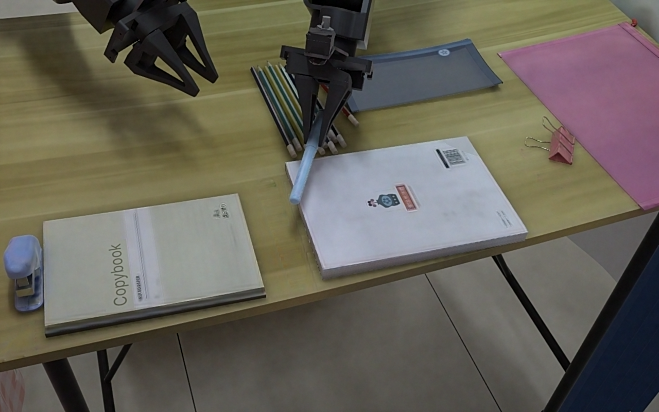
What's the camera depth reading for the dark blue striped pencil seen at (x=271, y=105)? 91.1 cm.
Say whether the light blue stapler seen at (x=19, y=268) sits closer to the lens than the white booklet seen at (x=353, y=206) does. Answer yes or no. Yes.
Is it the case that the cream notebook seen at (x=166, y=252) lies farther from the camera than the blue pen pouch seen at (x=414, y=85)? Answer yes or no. No.
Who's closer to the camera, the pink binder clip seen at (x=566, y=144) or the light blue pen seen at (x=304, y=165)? The light blue pen.
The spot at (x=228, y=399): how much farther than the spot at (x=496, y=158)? 55.8 cm.
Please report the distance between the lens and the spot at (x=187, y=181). 81.2 cm.
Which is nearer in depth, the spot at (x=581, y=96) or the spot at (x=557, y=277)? The spot at (x=581, y=96).
